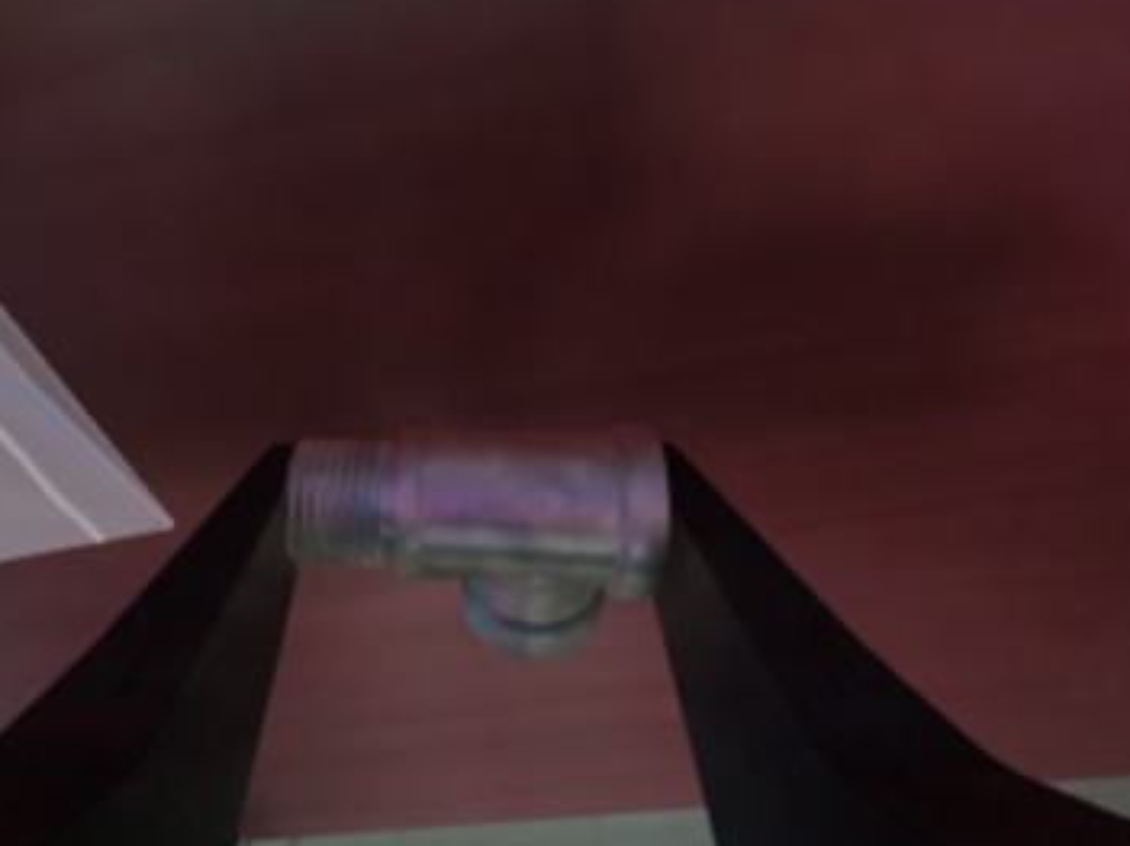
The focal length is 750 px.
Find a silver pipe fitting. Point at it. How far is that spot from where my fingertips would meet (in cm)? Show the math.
Where the fingertips would meet: at (459, 467), depth ~ 12.0 cm
Silver pipe fitting: at (445, 513), depth ~ 10.4 cm
Ahead = object depth - fingertip depth = 10.4 - 12.0 = -1.6 cm
Right of the fingertips ~ -0.2 cm
Down from the fingertips ~ 0.5 cm
Distance = sqrt(ahead**2 + right**2 + down**2) = sqrt((-1.6)**2 + (-0.2)**2 + 0.5**2) = 1.7 cm
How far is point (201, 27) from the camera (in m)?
0.105
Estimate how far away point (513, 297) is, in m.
0.136
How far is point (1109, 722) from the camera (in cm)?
25.6
